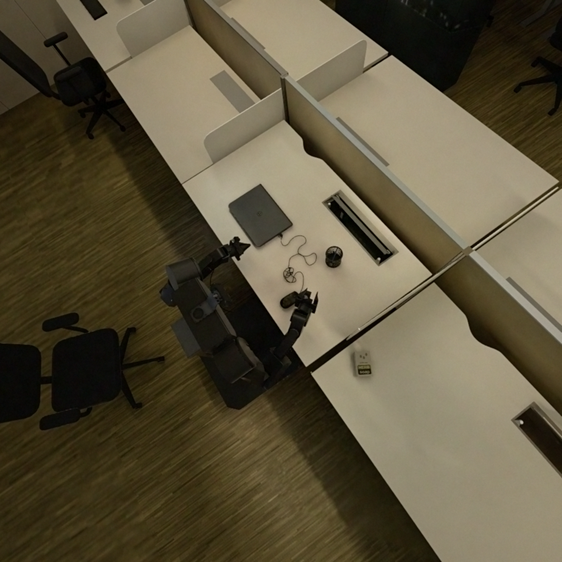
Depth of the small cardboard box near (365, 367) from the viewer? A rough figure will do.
Roughly 1.3 meters.
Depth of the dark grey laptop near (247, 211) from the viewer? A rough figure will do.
Roughly 1.7 meters.
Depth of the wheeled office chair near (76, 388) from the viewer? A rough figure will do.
Roughly 1.9 meters.
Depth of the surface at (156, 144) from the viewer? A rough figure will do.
Roughly 2.0 meters.
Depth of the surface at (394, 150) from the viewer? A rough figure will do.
Roughly 1.7 meters.
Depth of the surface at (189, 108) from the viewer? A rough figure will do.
Roughly 2.1 meters.
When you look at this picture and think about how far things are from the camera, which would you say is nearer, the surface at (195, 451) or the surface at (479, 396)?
The surface at (479, 396).
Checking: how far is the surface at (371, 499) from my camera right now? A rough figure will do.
Roughly 1.9 meters.
